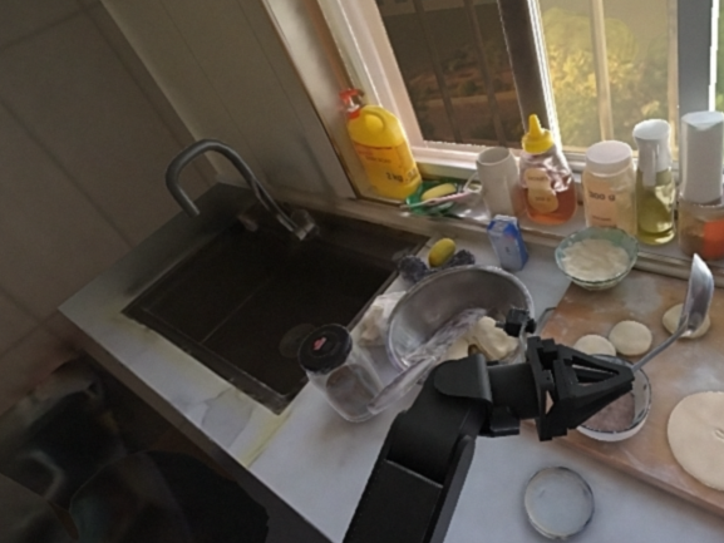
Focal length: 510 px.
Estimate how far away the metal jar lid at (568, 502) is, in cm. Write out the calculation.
Real span ≈ 8.6 cm
Endpoints: (523, 502), (594, 502)
Span in pixels = 594 − 523 = 71 px
Distance = focal length × real span / span in pixels = 510 × 8.6 / 71 = 61.8 cm
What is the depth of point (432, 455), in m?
0.466
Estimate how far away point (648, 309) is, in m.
0.780
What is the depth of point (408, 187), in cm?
116.0
